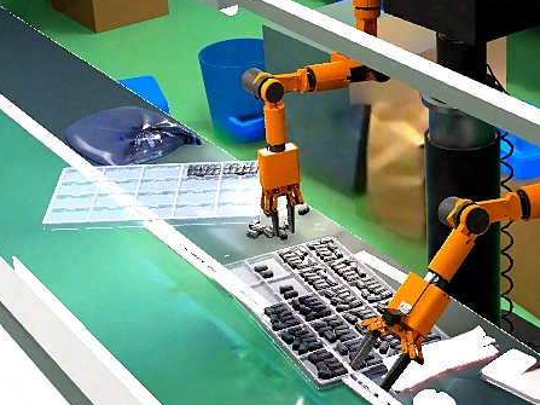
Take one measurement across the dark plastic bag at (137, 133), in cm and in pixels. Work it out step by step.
True span ≈ 28.7 cm
Endpoints: (72, 147), (180, 125)
Span in the image = √((180 − 72)² + (147 − 125)²) = 110 px
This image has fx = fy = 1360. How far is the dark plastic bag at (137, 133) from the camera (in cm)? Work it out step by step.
Depth = focal length × true span ÷ span in the image = 1360 × 28.7 ÷ 110 = 354.8 cm
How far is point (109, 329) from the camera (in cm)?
271.2
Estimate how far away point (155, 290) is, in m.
2.838
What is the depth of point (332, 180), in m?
4.809
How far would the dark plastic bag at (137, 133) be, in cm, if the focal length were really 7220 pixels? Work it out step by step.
Depth = focal length × true span ÷ span in the image = 7220 × 28.7 ÷ 110 = 1883.8 cm
